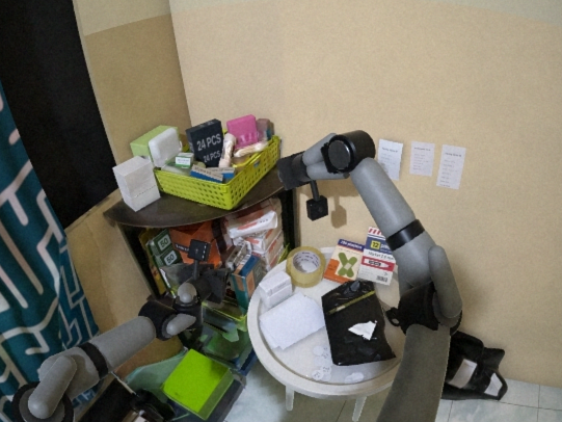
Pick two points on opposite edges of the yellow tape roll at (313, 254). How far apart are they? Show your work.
True span ≈ 11.7 cm
Opposite edges: (305, 246), (305, 287)
Span in the image = 287 − 246 = 41 px
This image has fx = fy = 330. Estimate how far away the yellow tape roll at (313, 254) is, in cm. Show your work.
Depth = focal length × true span / span in the image = 330 × 11.7 / 41 = 94.2 cm
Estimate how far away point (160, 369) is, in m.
0.944
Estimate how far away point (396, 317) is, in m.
0.742
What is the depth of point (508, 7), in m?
0.427
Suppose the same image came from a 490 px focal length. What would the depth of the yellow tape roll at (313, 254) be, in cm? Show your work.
Depth = focal length × true span / span in the image = 490 × 11.7 / 41 = 139.8 cm
